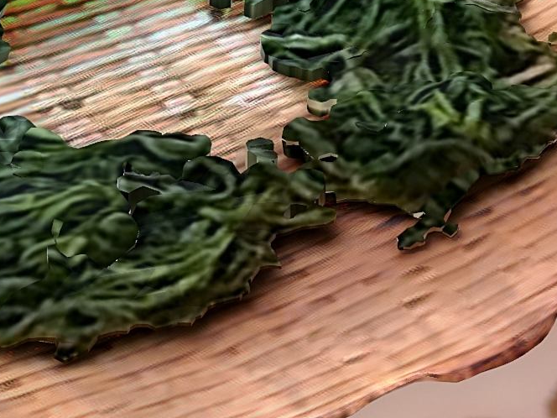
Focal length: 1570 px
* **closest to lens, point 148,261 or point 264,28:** point 148,261
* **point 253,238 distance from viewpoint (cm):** 60.9
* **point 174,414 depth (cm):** 53.3
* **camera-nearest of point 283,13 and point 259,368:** point 259,368
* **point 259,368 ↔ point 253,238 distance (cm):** 7.0
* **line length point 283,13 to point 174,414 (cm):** 25.6
